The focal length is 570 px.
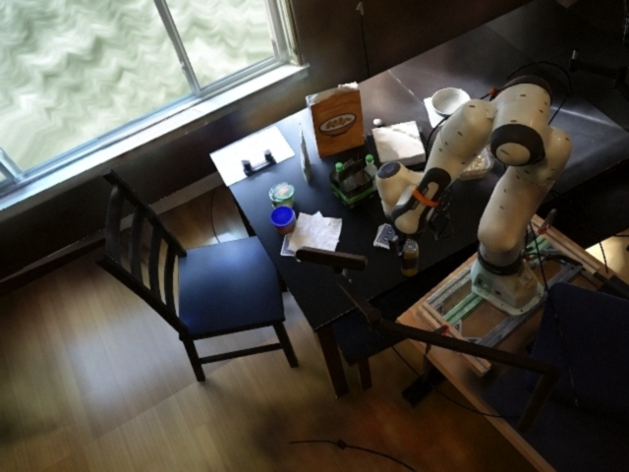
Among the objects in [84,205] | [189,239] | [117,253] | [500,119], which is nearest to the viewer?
[500,119]

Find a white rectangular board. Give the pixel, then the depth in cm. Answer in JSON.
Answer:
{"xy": [254, 151], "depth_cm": 234.6}

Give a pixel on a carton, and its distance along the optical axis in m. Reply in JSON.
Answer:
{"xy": [333, 126], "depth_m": 2.165}

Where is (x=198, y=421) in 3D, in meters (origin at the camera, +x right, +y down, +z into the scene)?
(-0.509, 0.810, 2.498)

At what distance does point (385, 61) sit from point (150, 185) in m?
1.485

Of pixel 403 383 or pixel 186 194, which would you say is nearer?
pixel 403 383

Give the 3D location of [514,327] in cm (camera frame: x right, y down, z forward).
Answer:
(58.7, 27.0, 167.5)

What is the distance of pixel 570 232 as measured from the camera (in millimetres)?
2284

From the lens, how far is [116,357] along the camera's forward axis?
273.3 centimetres

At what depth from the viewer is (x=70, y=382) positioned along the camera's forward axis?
269.2 centimetres

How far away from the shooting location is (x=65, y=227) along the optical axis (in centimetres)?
292.5

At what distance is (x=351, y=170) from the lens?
2.038 m

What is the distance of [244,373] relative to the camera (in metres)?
2.596

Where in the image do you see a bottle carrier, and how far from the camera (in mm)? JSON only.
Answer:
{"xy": [362, 187], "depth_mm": 2044}

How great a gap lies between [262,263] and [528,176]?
1.296 metres

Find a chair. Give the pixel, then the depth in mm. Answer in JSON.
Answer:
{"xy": [229, 274], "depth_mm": 2350}

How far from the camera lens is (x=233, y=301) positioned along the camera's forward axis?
2275 mm

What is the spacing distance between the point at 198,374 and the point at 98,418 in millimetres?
502

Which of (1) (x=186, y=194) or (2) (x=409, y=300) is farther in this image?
(1) (x=186, y=194)

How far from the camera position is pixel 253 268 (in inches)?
92.64

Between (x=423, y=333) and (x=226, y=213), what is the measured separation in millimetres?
2009
